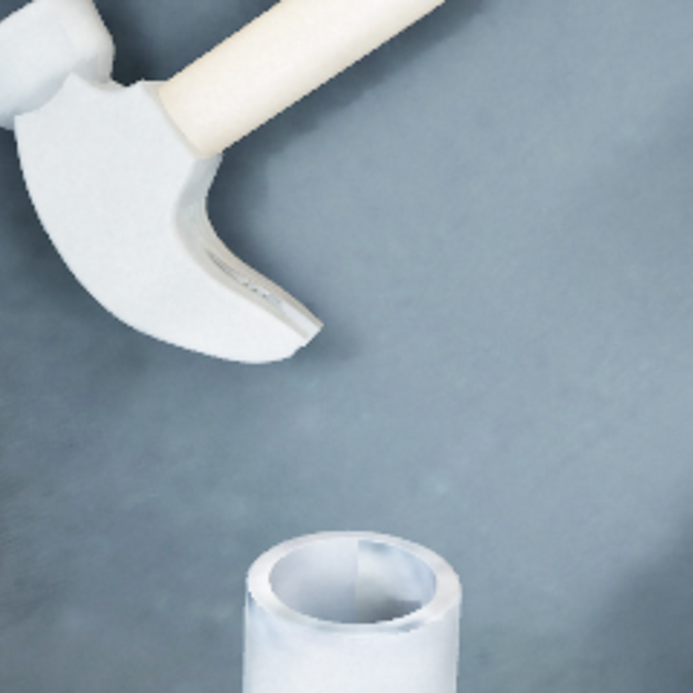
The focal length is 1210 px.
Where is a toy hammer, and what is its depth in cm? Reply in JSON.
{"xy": [122, 168], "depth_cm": 20.4}
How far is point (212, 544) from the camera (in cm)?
25.8
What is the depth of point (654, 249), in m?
0.219
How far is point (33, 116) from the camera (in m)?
0.206
